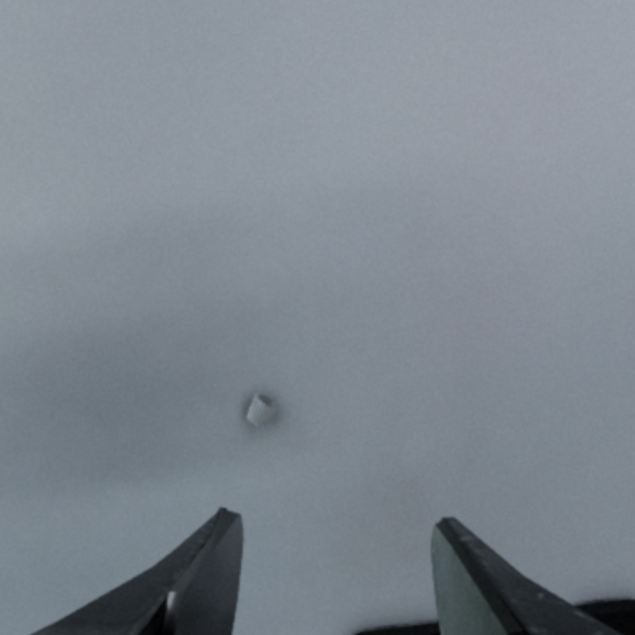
Input: The spot at (616, 626): how far in front of the fingers, along the direction the hand points?
Output: 4.7 in from the fingertips.
Input: how far left or right do the fingers have to go to be in line with the spot at (261, 410)
Output: 1.6 in to the left or so.
Input: Identify whether the spot at (616, 626) is left or right of the gripper in the image.
Output: Pretty sure it's right.
Input: Is the spot at (407, 632) to your left, gripper-wise? Answer yes or no.
Output: no
